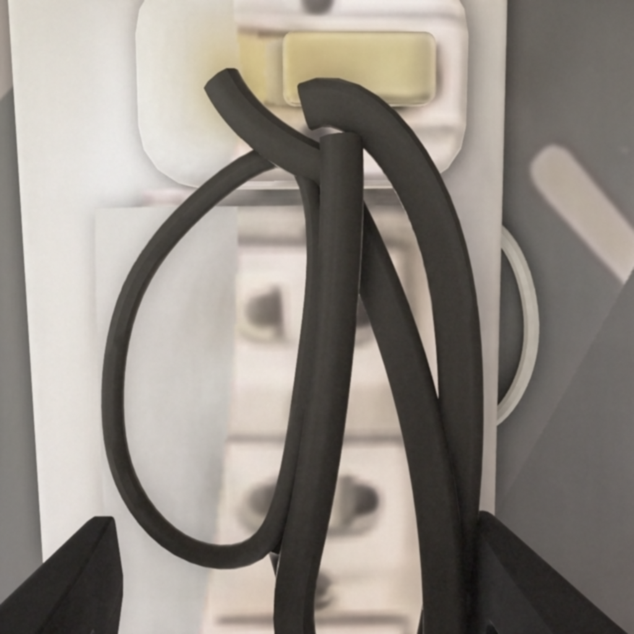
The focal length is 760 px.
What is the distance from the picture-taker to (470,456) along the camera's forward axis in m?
0.10

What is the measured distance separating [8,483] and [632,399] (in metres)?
0.15

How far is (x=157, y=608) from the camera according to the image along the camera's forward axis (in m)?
0.14

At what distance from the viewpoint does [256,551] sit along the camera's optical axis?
9.5 cm

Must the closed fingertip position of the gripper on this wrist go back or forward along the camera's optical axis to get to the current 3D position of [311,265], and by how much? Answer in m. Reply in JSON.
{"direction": "back", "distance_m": 0.018}

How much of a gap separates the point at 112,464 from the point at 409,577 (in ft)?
0.21

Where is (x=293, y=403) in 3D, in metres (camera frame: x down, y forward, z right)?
(0.010, 0.092, -0.003)

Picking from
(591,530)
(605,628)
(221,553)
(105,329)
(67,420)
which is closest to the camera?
(605,628)

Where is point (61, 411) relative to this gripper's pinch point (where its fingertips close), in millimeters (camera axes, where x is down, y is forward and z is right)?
(-13, 52, -51)

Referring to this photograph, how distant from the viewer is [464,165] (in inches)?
6.21

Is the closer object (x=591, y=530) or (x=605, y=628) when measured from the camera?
(x=605, y=628)

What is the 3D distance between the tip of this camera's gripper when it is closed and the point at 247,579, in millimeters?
35

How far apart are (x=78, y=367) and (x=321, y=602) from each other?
0.226ft

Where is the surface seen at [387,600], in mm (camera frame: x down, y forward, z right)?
(53, 141, 13)

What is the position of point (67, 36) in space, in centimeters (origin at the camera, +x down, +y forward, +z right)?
(-5.6, 15.0, -4.9)

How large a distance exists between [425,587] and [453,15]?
9.4 centimetres

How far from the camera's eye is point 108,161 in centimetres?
15.4

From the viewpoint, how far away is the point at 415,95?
12.9 cm

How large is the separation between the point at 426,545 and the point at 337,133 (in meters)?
0.05

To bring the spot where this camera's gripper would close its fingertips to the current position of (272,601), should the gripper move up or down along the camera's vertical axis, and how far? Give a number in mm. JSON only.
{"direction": "down", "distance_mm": 20}

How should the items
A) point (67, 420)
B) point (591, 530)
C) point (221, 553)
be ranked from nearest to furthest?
point (221, 553) < point (67, 420) < point (591, 530)

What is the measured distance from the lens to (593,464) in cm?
18.7

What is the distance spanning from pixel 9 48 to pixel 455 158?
0.329 feet

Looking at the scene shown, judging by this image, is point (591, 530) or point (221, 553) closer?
point (221, 553)

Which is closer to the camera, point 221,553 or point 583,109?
point 221,553

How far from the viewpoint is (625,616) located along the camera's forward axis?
0.634ft

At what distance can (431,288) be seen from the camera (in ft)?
0.31
